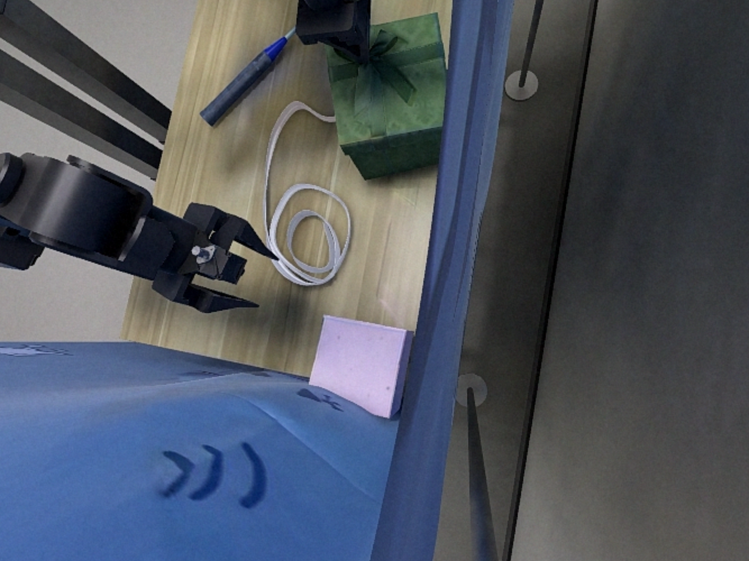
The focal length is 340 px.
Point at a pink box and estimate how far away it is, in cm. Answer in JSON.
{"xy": [381, 367], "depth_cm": 46.8}
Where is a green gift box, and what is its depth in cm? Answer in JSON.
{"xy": [400, 157], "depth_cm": 51.6}
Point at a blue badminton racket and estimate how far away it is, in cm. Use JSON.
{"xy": [250, 73], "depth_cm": 60.0}
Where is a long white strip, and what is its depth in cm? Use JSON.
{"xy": [283, 118], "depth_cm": 59.5}
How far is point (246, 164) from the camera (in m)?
0.609
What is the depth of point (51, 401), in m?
0.301
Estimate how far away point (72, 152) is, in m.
1.627
